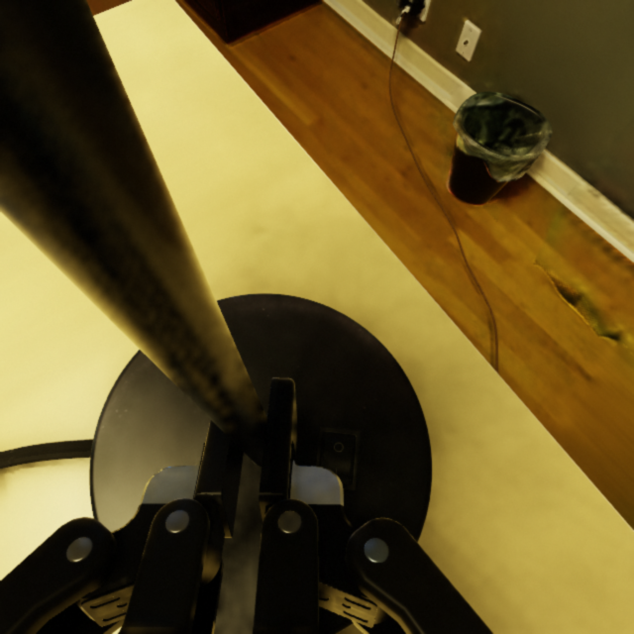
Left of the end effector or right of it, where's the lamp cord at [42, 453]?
Left.
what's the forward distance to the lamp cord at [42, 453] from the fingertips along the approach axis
1.2 centimeters.
